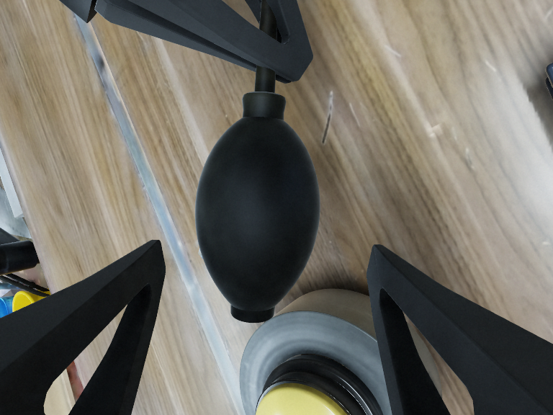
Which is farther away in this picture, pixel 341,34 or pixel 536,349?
Of pixel 341,34 and pixel 536,349, the one farther from the camera is pixel 341,34.
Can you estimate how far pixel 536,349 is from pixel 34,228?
A straight line from pixel 34,228 to pixel 536,349 would be 58.5 cm long.
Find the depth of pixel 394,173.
The depth of pixel 394,173 is 24.6 cm.
